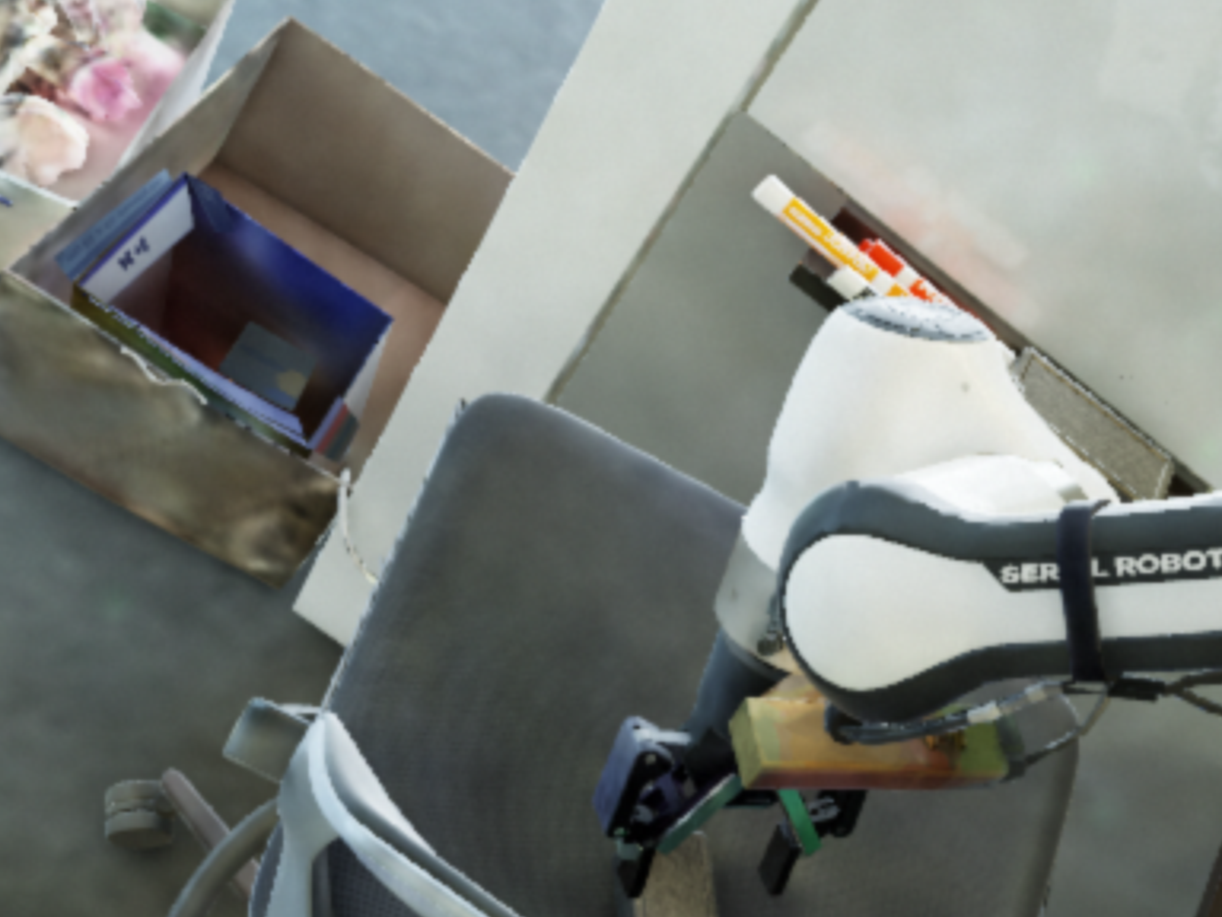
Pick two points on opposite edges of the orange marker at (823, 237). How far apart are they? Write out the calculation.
True span ≈ 10.2 cm
Edges: (760, 185), (887, 289)
Span in pixels = √((887 - 760)² + (289 - 185)²) = 164 px
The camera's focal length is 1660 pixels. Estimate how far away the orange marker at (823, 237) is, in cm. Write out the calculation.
Depth = focal length · true span / span in pixels = 1660 · 10.2 / 164 = 103.2 cm
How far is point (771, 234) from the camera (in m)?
1.113
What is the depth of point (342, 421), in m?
1.555
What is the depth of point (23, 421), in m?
1.648
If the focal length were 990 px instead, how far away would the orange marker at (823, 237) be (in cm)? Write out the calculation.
Depth = focal length · true span / span in pixels = 990 · 10.2 / 164 = 61.6 cm
